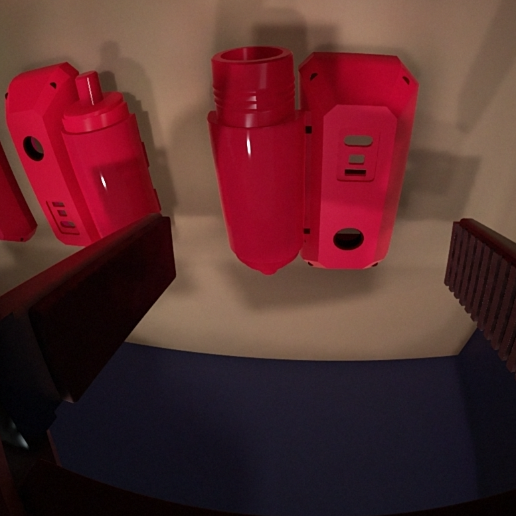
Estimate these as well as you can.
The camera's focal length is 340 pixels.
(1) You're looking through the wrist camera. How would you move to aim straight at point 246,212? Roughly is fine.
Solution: Move 2 centimeters left and 1 centimeter up to align with point 246,212.
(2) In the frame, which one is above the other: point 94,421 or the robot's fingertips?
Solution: In the frame, the robot's fingertips are above point 94,421.
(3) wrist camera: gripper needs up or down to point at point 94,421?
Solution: Down from the camera's view.
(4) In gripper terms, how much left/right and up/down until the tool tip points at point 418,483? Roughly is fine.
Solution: You'd go 7 centimeters right and 17 centimeters down.
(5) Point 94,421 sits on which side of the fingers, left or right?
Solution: Left, I think.
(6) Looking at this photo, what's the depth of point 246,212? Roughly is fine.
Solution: Close to 12 centimeters.
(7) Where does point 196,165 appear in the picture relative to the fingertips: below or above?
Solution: Point 196,165 appears above the fingertips in the picture.
